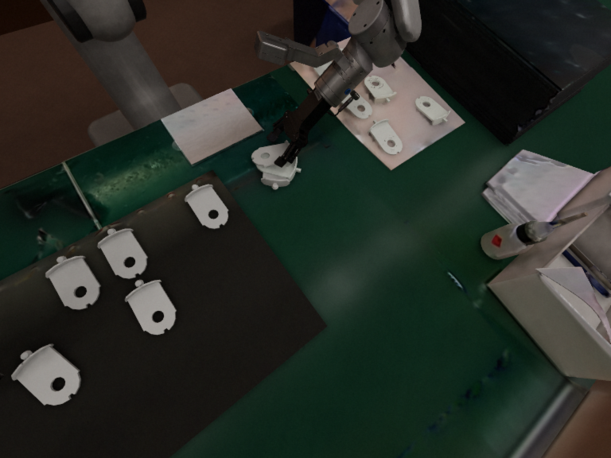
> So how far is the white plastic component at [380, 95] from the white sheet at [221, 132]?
39.5 cm
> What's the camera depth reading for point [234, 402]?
41.8 cm
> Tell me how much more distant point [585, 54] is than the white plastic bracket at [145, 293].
12.3 cm
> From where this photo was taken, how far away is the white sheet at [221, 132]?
58.1 cm
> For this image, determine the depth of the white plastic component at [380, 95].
65.5 cm
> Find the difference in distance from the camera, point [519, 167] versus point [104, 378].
21.0 cm
